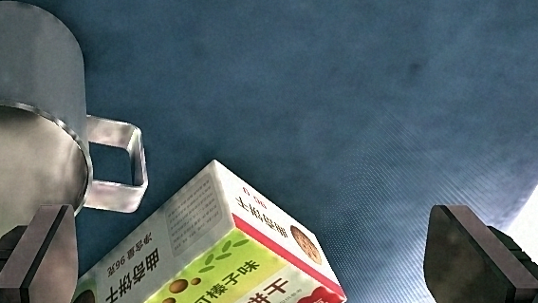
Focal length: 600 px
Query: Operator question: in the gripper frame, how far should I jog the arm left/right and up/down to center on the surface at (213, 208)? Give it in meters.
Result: left: 0.008, down: 0.064
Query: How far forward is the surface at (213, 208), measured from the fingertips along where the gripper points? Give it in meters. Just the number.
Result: 0.141
